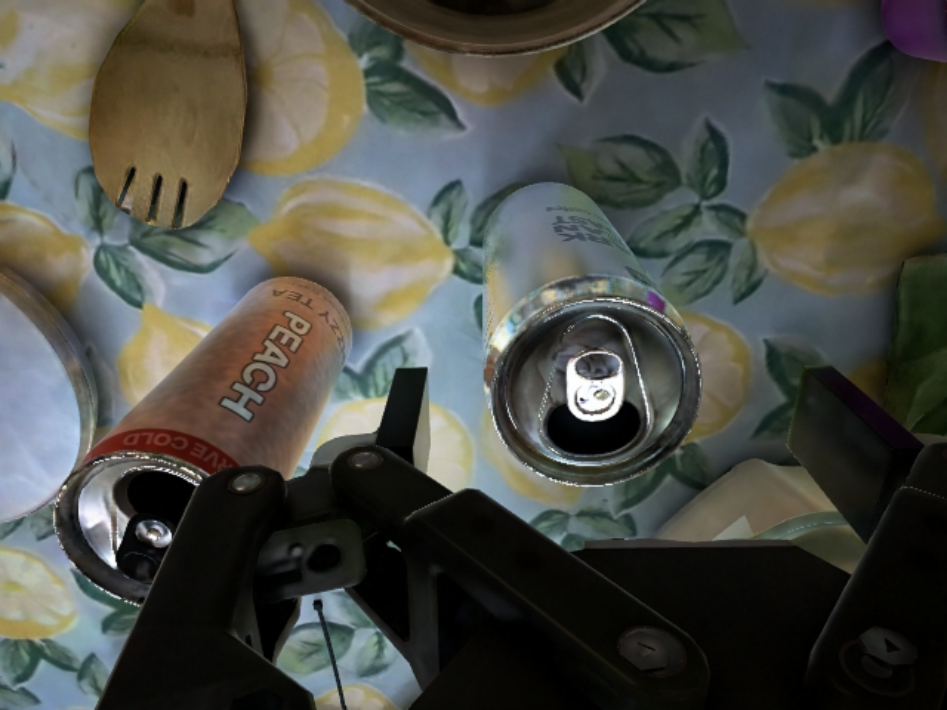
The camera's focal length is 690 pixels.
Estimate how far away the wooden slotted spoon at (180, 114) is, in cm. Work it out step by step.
True span ≈ 6.3 cm
Opposite edges: (90, 114), (244, 114)
Span in the image = 244 - 90 = 154 px
Depth = focal length · true span / span in the image = 690 · 6.3 / 154 = 28.2 cm
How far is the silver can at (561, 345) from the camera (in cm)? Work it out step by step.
True span ≈ 5.4 cm
Opposite edges: (487, 402), (652, 278)
Span in the image = √((652 - 487)² + (402 - 278)²) = 206 px
Depth = focal length · true span / span in the image = 690 · 5.4 / 206 = 18.1 cm
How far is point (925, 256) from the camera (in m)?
0.305
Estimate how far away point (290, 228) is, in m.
0.312
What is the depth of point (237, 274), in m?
0.321
